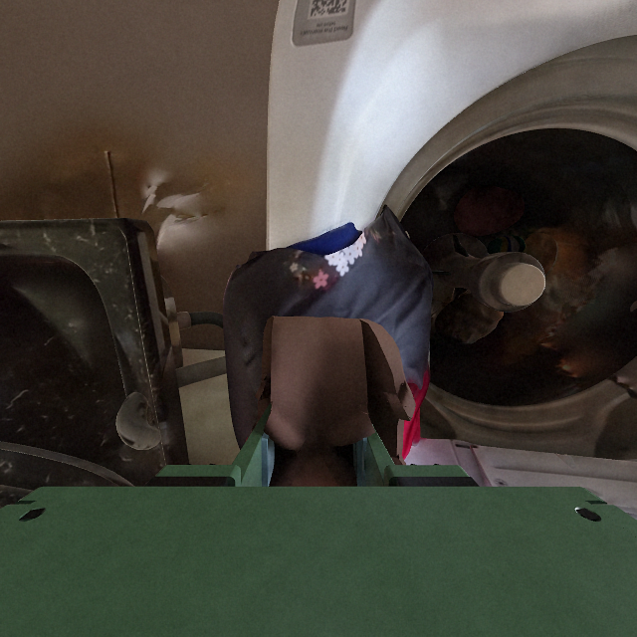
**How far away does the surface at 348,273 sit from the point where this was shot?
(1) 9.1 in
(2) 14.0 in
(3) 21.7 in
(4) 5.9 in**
(1) 9.1 in

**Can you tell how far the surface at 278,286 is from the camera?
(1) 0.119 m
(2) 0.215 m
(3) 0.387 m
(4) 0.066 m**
(2) 0.215 m

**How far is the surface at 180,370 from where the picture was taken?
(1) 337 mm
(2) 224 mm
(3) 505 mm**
(3) 505 mm

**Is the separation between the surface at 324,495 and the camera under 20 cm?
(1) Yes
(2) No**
(1) Yes

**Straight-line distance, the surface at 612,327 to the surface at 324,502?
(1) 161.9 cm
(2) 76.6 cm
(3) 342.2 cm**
(2) 76.6 cm

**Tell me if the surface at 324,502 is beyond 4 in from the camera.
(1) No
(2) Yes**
(1) No

